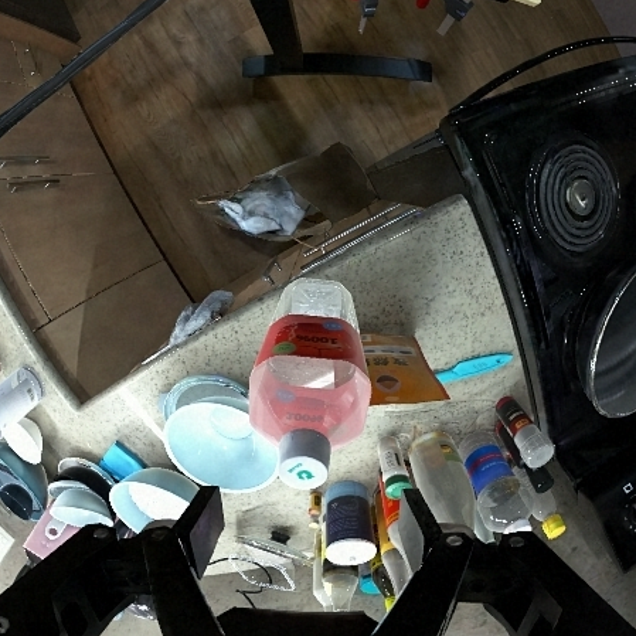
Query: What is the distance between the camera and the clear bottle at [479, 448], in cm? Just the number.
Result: 50.9
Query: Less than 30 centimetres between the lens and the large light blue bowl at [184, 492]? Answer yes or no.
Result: no
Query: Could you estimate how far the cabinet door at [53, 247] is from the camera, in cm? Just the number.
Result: 68.4
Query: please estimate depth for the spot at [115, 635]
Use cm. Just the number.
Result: 61.5
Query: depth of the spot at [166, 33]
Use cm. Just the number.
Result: 95.3
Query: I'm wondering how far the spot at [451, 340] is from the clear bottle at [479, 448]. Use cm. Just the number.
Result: 20.3
